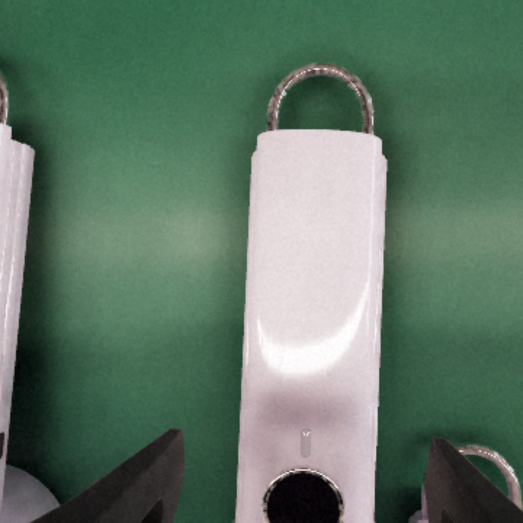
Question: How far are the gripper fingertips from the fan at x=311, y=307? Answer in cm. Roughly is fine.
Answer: Looks like 4 centimeters.

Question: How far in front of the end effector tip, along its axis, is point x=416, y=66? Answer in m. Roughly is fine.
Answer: 0.07 meters more.

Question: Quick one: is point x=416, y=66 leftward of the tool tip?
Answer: No.

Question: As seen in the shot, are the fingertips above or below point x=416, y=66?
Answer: In the shot, the fingertips are below point x=416, y=66.

